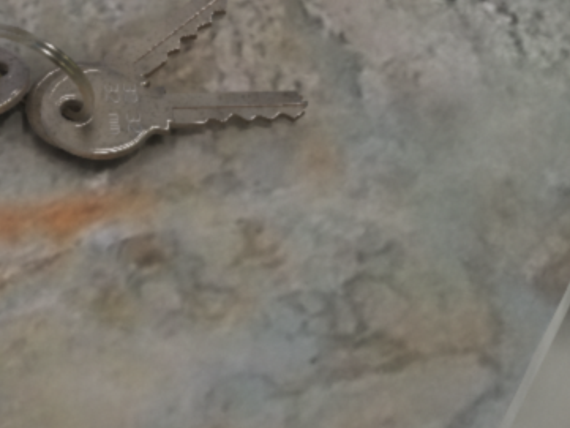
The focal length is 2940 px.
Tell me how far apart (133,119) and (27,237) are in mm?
25

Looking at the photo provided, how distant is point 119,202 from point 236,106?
24 mm

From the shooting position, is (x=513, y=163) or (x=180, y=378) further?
(x=513, y=163)

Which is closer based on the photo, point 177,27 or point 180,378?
point 180,378

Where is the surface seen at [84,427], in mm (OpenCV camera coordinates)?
(-28, 29, 404)

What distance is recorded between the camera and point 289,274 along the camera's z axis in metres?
0.422

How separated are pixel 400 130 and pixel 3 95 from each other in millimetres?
59

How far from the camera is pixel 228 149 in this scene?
43.6 centimetres

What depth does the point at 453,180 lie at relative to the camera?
1.426 ft

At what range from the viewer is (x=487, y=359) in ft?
1.361

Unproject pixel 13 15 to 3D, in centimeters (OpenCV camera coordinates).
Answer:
(-4.2, -3.0, 45.0)

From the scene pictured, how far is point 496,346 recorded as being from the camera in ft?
1.365

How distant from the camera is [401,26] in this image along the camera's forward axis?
1.486 ft

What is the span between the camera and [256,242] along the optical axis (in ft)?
1.396

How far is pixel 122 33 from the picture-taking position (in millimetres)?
449
